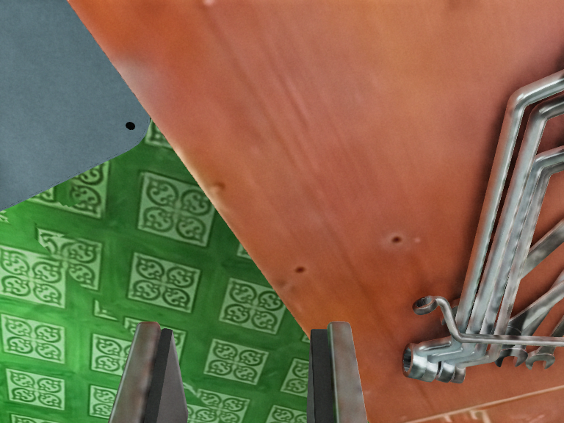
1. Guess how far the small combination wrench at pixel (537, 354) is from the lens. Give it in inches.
approximately 16.8 inches
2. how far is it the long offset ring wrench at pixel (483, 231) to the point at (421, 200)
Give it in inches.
approximately 1.5 inches
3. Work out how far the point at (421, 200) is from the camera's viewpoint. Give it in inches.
approximately 13.4 inches
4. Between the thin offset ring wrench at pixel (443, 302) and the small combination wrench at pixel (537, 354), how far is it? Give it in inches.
approximately 4.2 inches
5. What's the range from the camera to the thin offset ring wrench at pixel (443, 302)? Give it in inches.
approximately 14.8 inches
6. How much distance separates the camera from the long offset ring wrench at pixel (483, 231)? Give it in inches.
approximately 13.1 inches
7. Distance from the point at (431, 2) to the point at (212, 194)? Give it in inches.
approximately 6.0 inches
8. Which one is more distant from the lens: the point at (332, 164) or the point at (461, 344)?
the point at (461, 344)
